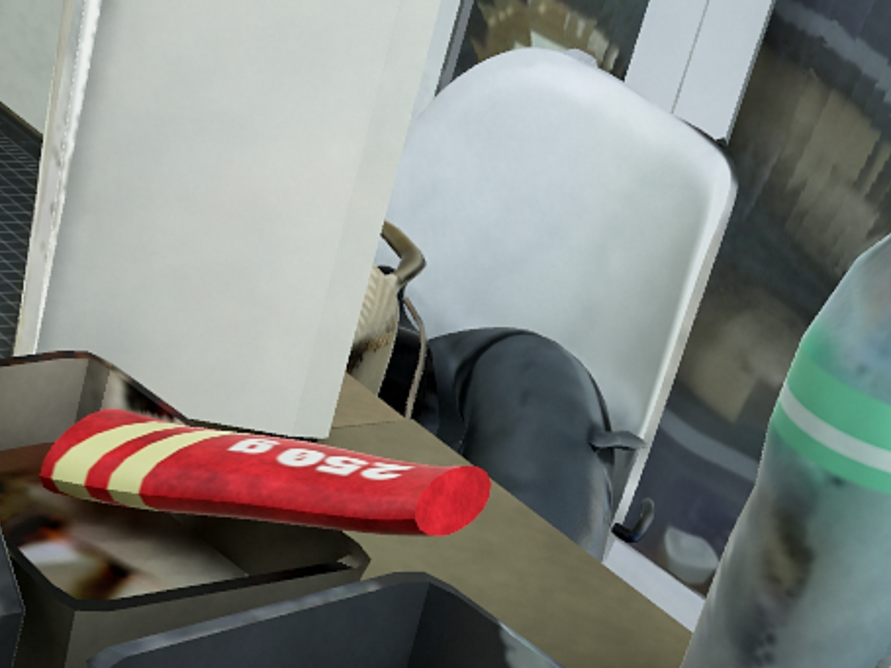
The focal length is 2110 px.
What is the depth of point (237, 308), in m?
0.843
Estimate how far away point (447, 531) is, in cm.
69.0
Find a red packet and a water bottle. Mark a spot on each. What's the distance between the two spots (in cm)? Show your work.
Red packet: at (255, 488), depth ≈ 70.5 cm
Water bottle: at (766, 659), depth ≈ 69.4 cm
Difference across the image ≈ 17.8 cm
Depth difference = 70.5 − 69.4 = 1.1 cm
Distance = √(difference across the image² + depth difference²) = √(17.8² + 1.1²) = 17.8 cm
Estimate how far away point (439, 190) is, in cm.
158.8
